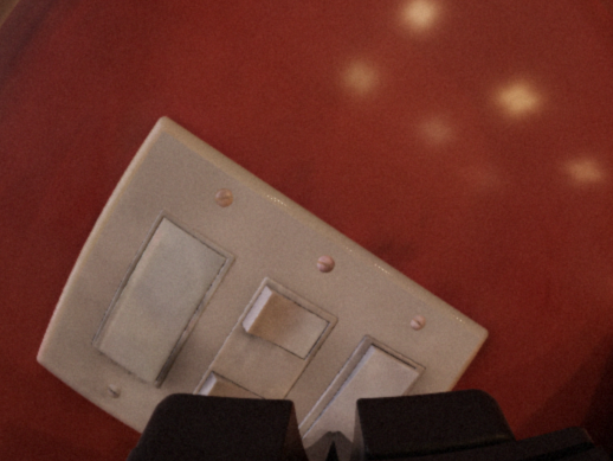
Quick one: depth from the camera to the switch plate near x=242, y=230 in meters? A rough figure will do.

0.13 metres

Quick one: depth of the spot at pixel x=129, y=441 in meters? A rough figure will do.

0.14 metres

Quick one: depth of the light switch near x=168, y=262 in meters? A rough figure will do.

0.13 metres

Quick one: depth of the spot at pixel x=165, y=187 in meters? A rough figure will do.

0.13 metres

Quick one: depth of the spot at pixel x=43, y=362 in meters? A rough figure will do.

0.13 metres

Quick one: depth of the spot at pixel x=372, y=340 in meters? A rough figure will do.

0.14 metres

